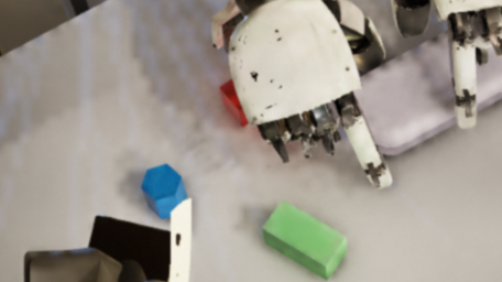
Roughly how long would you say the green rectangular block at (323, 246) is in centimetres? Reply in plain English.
The longest side of the green rectangular block at (323, 246) is approximately 6.4 centimeters.
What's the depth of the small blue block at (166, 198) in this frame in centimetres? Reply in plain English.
The photo places the small blue block at (166, 198) at a depth of 104.5 centimeters.
